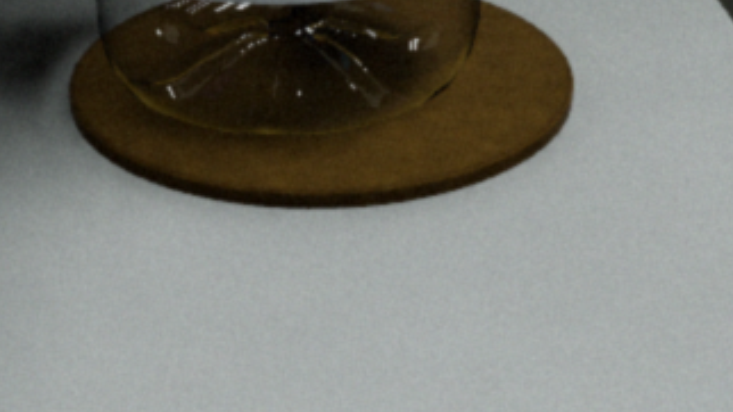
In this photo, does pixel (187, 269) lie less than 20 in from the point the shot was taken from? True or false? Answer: True
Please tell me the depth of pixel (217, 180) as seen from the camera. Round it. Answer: 9 in
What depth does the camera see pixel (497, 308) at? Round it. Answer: 8 in
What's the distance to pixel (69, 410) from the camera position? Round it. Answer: 7 in
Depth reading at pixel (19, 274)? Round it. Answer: 8 in
